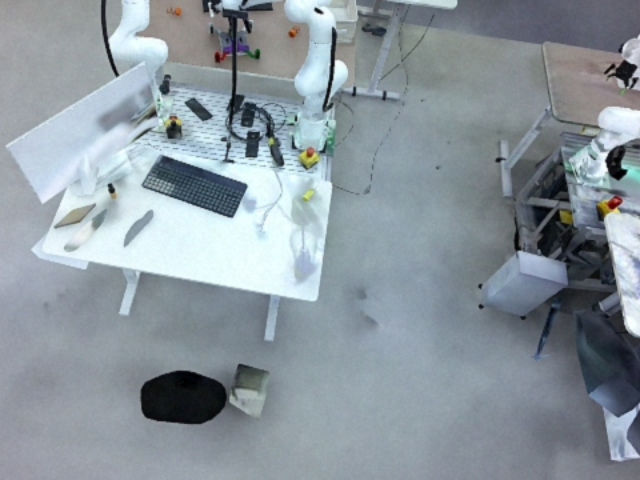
1. Is the spot at (x=146, y=143) more in the foreground than the spot at (x=407, y=107)?
yes
2. Verify: the keyboard at (x=219, y=187) has smaller depth from the camera than the spot at (x=403, y=78).
yes
3. The spot at (x=170, y=116) vs the white screen at (x=95, y=126): how much deeper into the scene is the first? In centimeters, please. Roughly is fine. Spell it out.
fifty-six centimetres
4. Quick check: how far is the spot at (x=146, y=143) from the keyboard at (x=219, y=187)? In centimeters, please. Roughly is fine. Spell it out.
forty-eight centimetres
5. So how far away from us is the spot at (x=446, y=302) in this picture? In centimeters, please. Roughly is fine. Spell it out.
three hundred twenty-one centimetres
6. Can you measure the white screen at (x=95, y=126) to the spot at (x=403, y=78)? In centimeters, please. Roughly is fine. Spell it out.
two hundred sixty centimetres
7. how far away is the spot at (x=170, y=116) from the spot at (x=339, y=290)
In centimeters, please. Roughly is fine. Spell it out.
one hundred thirty-five centimetres
8. Is the spot at (x=339, y=290) nearer the camera than the spot at (x=59, y=159) is?
no
